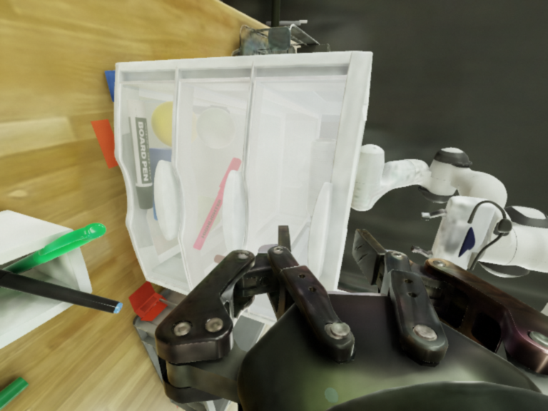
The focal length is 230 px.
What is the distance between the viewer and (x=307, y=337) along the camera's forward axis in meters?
0.07

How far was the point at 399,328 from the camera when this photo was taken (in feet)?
0.24

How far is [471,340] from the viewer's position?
0.241ft

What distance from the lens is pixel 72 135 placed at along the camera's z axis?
0.26 meters

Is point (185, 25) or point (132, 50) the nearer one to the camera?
point (132, 50)

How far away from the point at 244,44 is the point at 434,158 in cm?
79.1

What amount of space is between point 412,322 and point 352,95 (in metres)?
0.15

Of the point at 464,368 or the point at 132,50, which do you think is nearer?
the point at 464,368

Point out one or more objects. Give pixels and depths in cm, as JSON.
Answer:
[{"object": "green marker", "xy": [29, 260], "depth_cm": 18.2}, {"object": "black marker", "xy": [15, 282], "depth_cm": 18.0}]

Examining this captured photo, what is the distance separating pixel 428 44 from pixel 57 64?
1.14m

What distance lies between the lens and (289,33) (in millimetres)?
456

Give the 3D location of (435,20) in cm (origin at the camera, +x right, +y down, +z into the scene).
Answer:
(59.5, -68.1, 83.1)

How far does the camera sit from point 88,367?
1.041 feet

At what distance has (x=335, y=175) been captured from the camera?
17.3cm

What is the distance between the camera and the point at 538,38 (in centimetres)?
76.3

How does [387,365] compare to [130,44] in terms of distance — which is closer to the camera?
[387,365]

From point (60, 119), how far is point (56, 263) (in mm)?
154

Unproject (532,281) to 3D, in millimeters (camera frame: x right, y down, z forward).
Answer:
(1253, 368, 1094)
